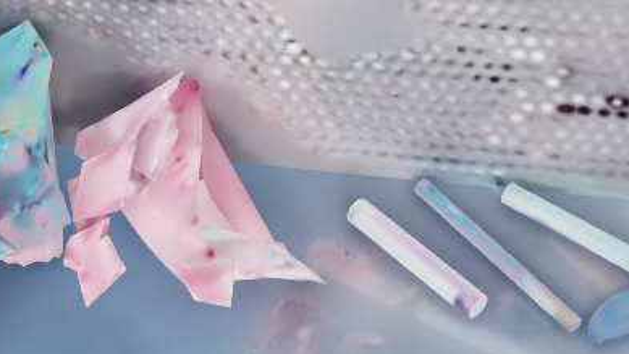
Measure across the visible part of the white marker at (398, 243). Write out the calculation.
Real span ~ 10.4 cm
Edge pixels: (350, 205), (481, 310)
Apparent span = sqrt((481 - 350)**2 + (310 - 205)**2) = 168 px
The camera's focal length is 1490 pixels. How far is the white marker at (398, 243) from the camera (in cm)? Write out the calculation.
Distance = focal length * real span / apparent span = 1490 * 10.4 / 168 = 92.2 cm
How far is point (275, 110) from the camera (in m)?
0.91
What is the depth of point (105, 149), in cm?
87.5
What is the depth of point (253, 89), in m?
0.90
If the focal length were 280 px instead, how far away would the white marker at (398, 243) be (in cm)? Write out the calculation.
Distance = focal length * real span / apparent span = 280 * 10.4 / 168 = 17.3 cm
